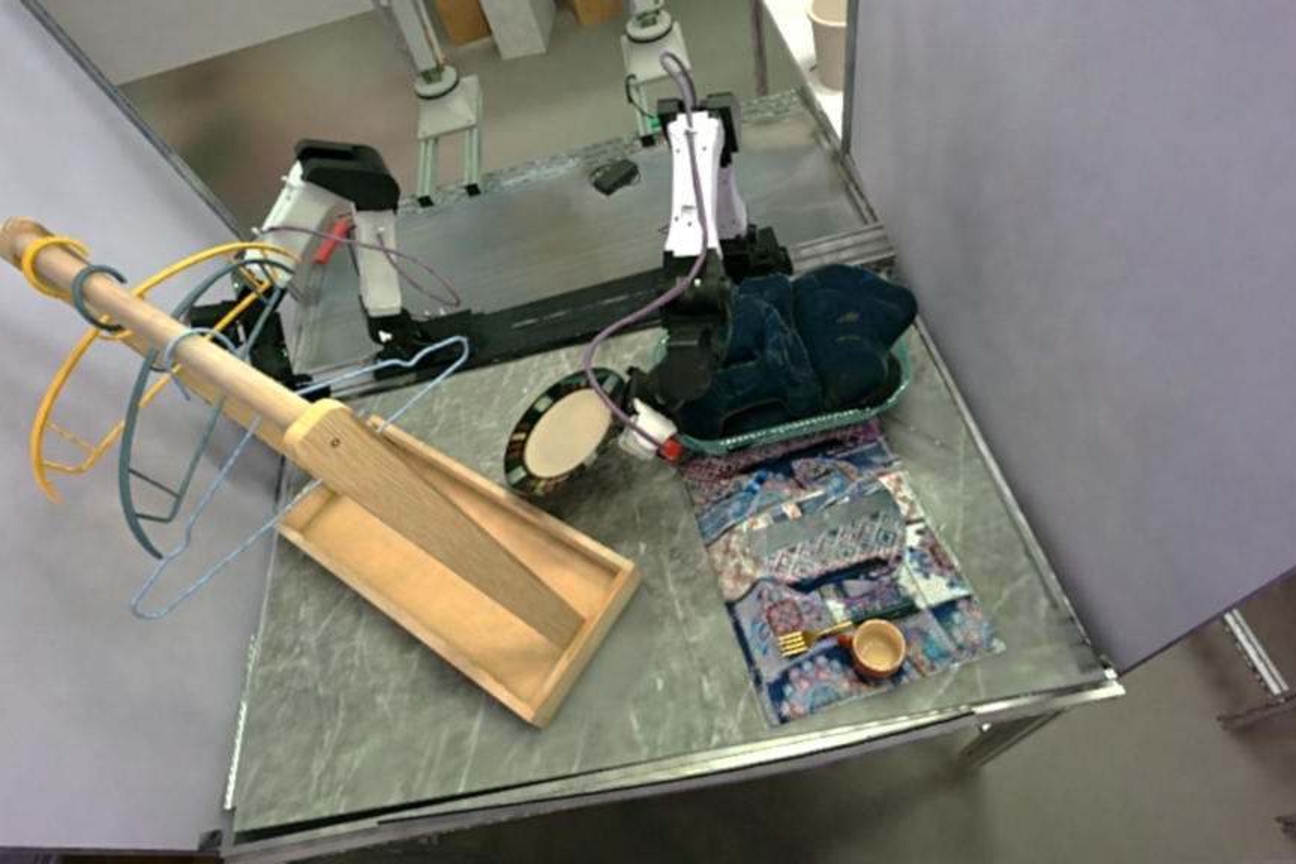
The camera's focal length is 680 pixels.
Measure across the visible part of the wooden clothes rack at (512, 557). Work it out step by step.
True size ≈ 23.9 cm
Edge pixels: (335, 574), (421, 442)
Apparent size = √((421 - 335)² + (574 - 442)²) = 158 px
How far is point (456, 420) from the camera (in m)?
1.198
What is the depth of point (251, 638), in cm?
105.0
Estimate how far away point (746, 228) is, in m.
1.113
